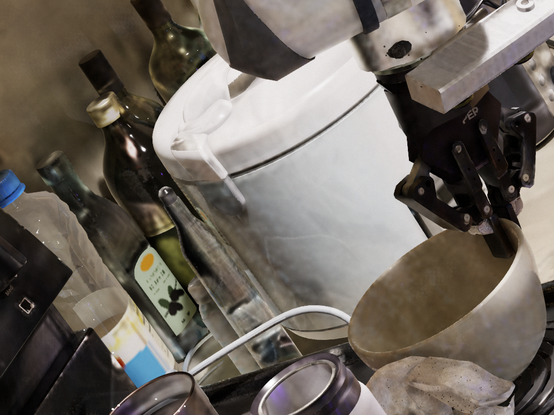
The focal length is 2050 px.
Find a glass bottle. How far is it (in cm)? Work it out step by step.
Pixel: (213, 254)
Edges: (192, 270), (227, 246)
Apparent size = √((227 − 192)² + (270 − 246)²) = 42 px
True size ≈ 3.8 cm
Depth = focal length × true size / apparent size = 2050 × 3.8 / 42 = 185.5 cm
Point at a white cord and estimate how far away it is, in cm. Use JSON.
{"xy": [259, 329], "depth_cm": 175.8}
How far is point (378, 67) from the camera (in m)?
1.482
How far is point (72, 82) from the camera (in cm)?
210.6
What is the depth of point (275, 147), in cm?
174.4
